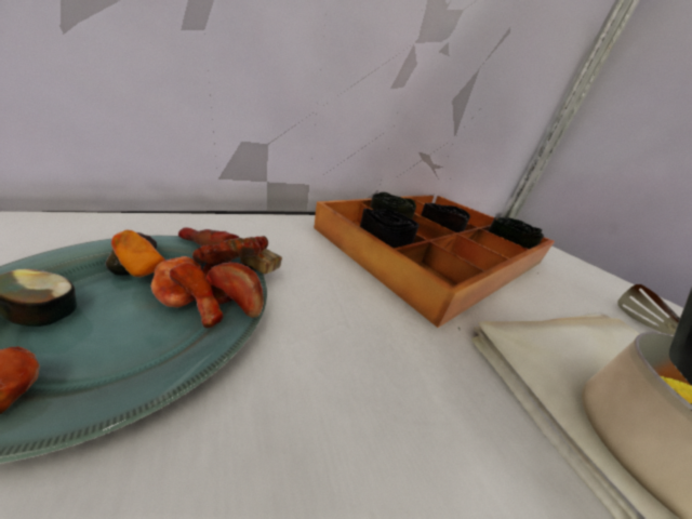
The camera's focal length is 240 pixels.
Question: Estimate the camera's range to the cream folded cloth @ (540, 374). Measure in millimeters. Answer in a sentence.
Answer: It's 217mm away.

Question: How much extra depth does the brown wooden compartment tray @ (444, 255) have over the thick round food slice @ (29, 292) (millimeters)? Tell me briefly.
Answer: 171mm.

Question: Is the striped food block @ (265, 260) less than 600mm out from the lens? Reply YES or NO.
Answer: YES

